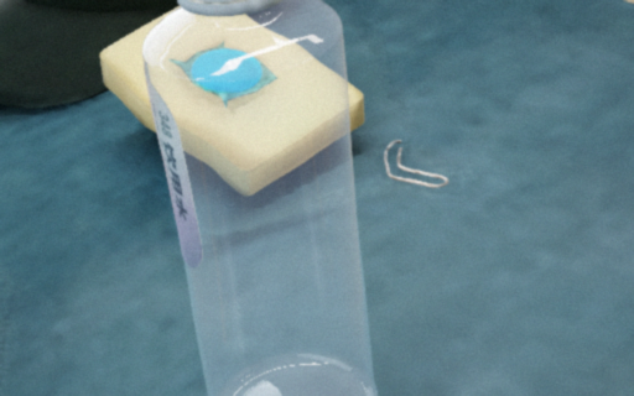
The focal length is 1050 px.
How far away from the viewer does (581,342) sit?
0.384 meters

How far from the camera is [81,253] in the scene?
462 millimetres

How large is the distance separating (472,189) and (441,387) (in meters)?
0.125

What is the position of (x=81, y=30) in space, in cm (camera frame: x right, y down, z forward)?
(-13.6, -9.7, 60.7)

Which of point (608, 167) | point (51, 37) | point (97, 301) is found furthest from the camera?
point (51, 37)

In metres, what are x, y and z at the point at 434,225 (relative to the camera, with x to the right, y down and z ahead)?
(0.050, 0.012, 0.453)

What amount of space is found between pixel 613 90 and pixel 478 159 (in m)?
0.092

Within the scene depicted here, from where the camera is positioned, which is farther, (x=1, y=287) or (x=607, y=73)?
(x=607, y=73)

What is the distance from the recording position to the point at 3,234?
481 mm

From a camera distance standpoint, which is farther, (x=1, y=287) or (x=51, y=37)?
(x=51, y=37)

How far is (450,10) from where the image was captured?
0.632 meters

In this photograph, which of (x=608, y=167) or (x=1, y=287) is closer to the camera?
(x=1, y=287)

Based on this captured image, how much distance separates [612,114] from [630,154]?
0.037m

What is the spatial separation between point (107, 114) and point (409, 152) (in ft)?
0.560

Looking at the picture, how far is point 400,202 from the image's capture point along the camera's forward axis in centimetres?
47.0

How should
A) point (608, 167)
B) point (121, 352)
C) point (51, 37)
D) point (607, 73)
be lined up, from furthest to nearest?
1. point (51, 37)
2. point (607, 73)
3. point (608, 167)
4. point (121, 352)

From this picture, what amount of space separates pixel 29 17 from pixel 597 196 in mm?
344

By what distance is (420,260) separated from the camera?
434 millimetres

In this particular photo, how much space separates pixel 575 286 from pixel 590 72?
0.178m

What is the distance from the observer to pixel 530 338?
15.29 inches

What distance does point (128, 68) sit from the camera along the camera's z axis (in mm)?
506

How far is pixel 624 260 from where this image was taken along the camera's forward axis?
420 millimetres

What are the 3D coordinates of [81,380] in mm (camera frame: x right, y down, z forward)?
(-88, 68, 394)
